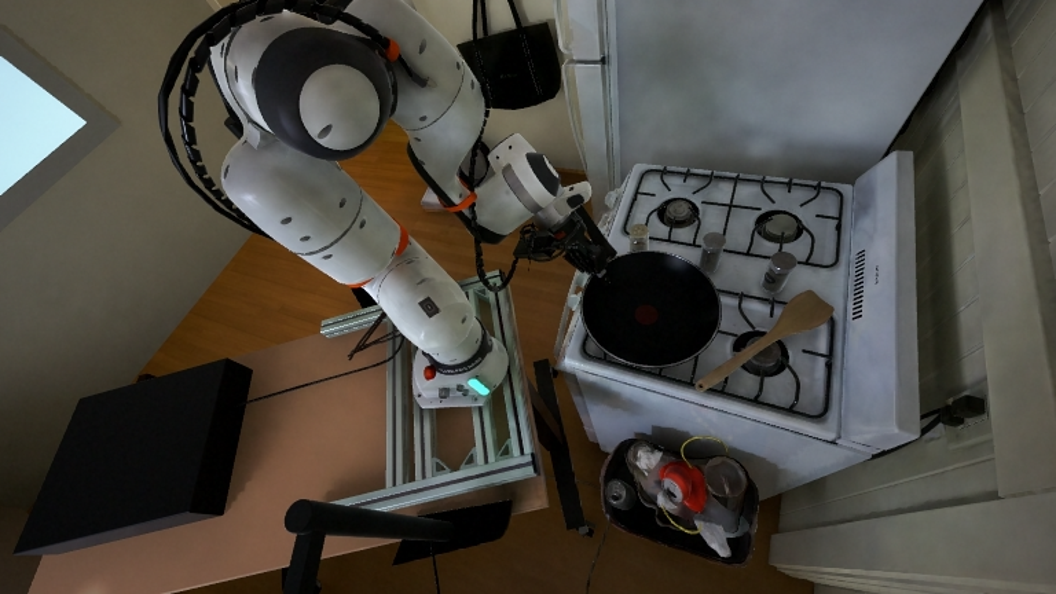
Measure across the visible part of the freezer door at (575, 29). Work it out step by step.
Real size ≈ 11.4 cm
Opposite edges: (557, 31), (603, 28)
Size in the image = √((603 − 557)² + (31 − 28)²) = 46 px
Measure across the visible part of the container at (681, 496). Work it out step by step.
Real size ≈ 25.1 cm
Opposite edges: (639, 496), (744, 496)
Size in the image = 744 − 639 = 105 px
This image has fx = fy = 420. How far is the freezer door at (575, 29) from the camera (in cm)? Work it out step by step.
Depth = focal length × real size ÷ size in the image = 420 × 11.4 ÷ 46 = 104.1 cm
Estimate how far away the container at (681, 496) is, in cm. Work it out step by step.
Depth = focal length × real size ÷ size in the image = 420 × 25.1 ÷ 105 = 100.4 cm
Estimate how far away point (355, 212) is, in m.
0.47
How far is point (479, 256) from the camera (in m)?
0.69
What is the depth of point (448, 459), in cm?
89.9
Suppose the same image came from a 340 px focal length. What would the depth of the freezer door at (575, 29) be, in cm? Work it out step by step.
Depth = focal length × real size ÷ size in the image = 340 × 11.4 ÷ 46 = 84.3 cm
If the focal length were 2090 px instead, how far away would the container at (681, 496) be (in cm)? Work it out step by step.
Depth = focal length × real size ÷ size in the image = 2090 × 25.1 ÷ 105 = 499.6 cm
